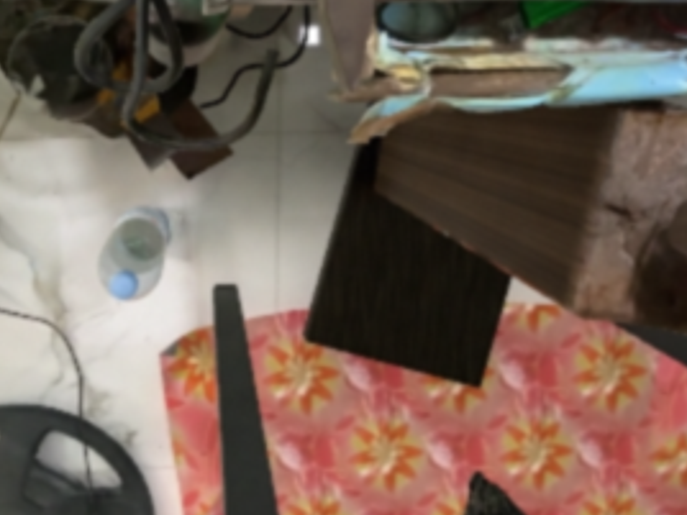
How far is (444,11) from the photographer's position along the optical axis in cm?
47.9

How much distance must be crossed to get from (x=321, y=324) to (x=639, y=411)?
613 mm

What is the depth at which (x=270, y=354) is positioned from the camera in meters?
1.153

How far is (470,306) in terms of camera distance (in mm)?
1164

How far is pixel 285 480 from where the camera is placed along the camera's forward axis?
1220mm

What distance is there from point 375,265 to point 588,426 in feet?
1.688

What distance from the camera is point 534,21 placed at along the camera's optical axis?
48.3cm

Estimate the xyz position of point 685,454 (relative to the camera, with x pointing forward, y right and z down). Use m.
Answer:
(1.365, 0.602, 0.352)

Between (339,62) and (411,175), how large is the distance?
55.1 centimetres

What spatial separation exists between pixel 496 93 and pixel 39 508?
1.050 m

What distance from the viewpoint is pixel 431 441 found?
1258 mm

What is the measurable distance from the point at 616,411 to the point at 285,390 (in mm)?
595

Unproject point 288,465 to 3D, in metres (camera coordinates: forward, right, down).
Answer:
(1.214, -0.106, 0.370)

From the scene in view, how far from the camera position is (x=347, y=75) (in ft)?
1.214

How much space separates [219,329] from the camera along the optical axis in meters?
0.906

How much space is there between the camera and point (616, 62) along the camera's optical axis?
45.9cm

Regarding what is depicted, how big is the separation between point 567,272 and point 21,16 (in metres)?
0.795

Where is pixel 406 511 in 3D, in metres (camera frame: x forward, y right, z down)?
(1.284, 0.103, 0.461)
